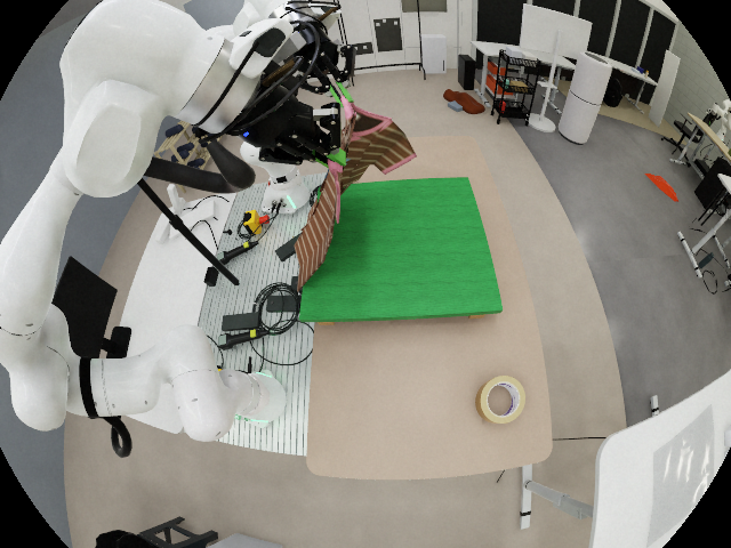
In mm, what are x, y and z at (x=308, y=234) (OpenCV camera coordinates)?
(-144, -101, 697)

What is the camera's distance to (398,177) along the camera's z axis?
96.5 centimetres

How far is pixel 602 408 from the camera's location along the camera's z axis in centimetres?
113.3

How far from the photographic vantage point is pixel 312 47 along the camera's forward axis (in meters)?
0.363

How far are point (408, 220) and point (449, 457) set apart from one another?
0.604 metres

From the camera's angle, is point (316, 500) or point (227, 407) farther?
point (316, 500)

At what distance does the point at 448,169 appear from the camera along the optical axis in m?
0.957

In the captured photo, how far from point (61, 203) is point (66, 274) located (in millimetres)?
1003

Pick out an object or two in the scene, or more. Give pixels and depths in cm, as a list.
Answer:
- board (415, 233): 70.9 cm

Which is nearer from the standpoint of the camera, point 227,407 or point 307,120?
point 307,120

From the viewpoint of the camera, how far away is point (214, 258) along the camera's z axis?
32.66 inches

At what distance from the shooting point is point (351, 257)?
699 millimetres

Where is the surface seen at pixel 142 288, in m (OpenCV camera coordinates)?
(-1.148, 0.073, 1.110)

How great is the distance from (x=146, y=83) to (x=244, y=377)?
63.6 centimetres

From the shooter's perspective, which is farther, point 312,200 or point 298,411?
point 312,200

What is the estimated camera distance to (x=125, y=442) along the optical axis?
1.193 feet

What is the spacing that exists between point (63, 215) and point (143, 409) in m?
0.357

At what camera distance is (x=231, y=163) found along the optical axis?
21.9 cm
